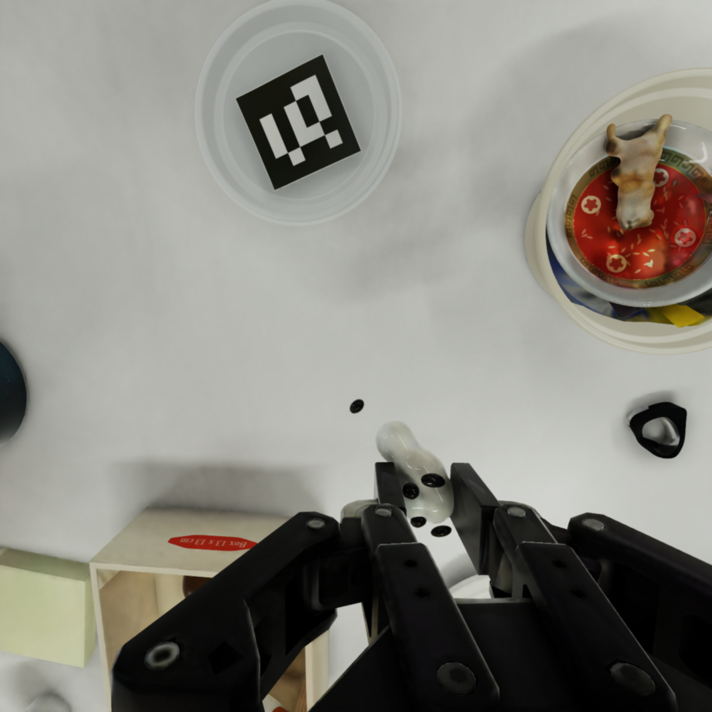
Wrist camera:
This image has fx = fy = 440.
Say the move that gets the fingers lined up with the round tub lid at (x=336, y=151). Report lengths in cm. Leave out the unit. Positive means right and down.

[-3.3, -15.5]

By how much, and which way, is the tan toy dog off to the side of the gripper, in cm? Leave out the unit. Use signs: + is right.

+9.9

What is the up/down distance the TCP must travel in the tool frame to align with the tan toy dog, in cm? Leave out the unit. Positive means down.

-11.3

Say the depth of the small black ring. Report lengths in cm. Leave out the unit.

26.3

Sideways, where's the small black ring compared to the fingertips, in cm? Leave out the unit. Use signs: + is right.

+14.7

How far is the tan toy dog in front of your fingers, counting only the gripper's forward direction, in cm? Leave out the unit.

4.2

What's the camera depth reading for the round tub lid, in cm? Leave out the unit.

25.4

